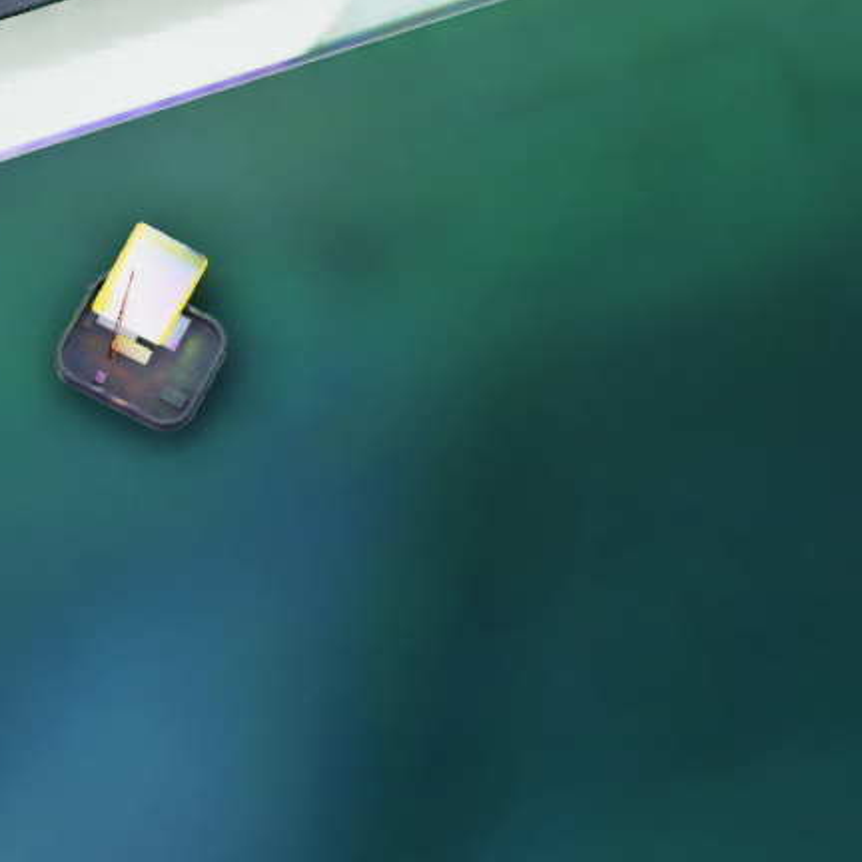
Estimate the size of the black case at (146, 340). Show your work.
Real span ≈ 5.9 cm
Edge pixels: (110, 406), (195, 251)
Apparent span = √((195 − 110)² + (406 − 251)²) = 177 px
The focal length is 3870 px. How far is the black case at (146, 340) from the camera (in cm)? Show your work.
Depth = focal length × real span ÷ apparent span = 3870 × 5.9 ÷ 177 = 129.0 cm
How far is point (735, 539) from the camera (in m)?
1.289
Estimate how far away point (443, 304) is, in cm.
130.4
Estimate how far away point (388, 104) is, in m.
1.318
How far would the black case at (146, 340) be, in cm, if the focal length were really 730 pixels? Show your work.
Depth = focal length × real span ÷ apparent span = 730 × 5.9 ÷ 177 = 24.3 cm
